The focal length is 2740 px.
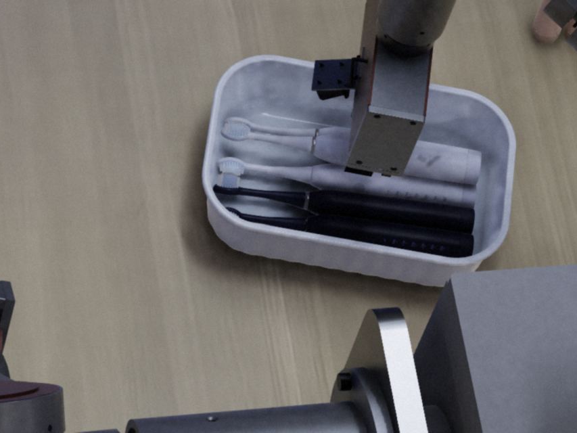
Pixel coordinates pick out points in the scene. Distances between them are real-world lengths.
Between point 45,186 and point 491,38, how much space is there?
1.339ft

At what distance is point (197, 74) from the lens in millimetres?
2258

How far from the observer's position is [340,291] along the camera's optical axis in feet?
7.155

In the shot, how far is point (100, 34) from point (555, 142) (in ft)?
1.270

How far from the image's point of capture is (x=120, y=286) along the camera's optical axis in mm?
2153

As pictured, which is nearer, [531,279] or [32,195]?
[531,279]

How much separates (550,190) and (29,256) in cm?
43.4

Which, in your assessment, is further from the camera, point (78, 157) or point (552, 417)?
point (78, 157)

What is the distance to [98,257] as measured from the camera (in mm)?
2163

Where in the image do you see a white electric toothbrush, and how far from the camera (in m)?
(431, 166), 2.192 m

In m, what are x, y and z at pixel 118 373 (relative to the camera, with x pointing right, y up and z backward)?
(-0.132, -0.121, -2.117)

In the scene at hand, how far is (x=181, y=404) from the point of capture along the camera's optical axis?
211.3 centimetres

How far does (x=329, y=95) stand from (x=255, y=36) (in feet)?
0.620

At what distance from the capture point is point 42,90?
2.228 meters

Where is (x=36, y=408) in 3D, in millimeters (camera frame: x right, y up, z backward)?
(-131, -100, -1429)

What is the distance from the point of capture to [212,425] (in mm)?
1468

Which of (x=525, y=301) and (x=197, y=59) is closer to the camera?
(x=525, y=301)

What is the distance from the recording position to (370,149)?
2.049 metres
